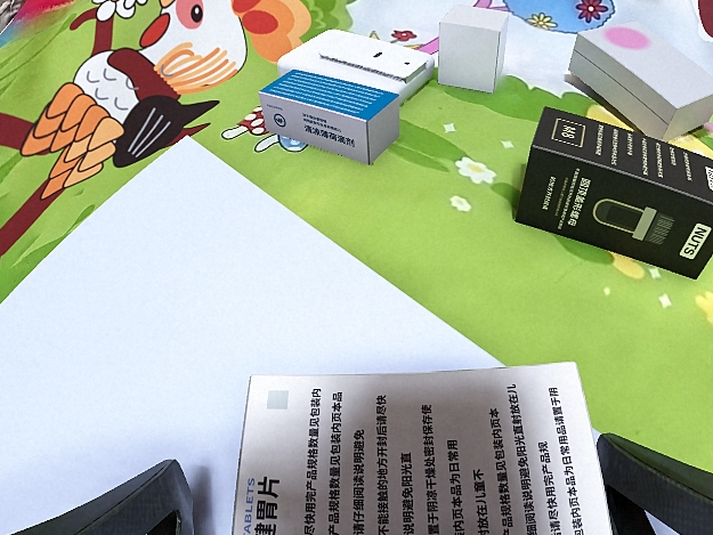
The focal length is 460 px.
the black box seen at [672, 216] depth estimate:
13.9 centimeters.
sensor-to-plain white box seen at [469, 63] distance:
24.2 centimeters.
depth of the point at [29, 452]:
11.8 centimeters.
